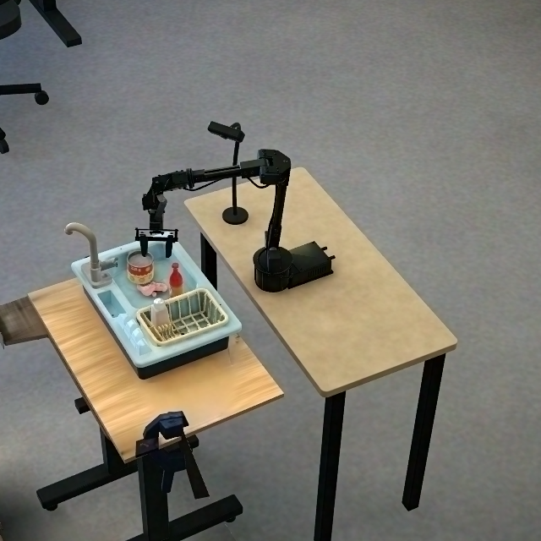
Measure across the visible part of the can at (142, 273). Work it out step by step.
Real size ~ 6.1 cm
Opposite edges: (127, 273), (153, 273)
Size in pixels = 153 - 127 = 26 px
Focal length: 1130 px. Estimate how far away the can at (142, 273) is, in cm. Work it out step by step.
Depth = focal length * real size / size in pixels = 1130 * 6.1 / 26 = 265.1 cm
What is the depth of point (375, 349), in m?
2.72
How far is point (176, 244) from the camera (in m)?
2.82
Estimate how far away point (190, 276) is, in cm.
274.2
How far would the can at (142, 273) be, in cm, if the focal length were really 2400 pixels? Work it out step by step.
Depth = focal length * real size / size in pixels = 2400 * 6.1 / 26 = 563.1 cm
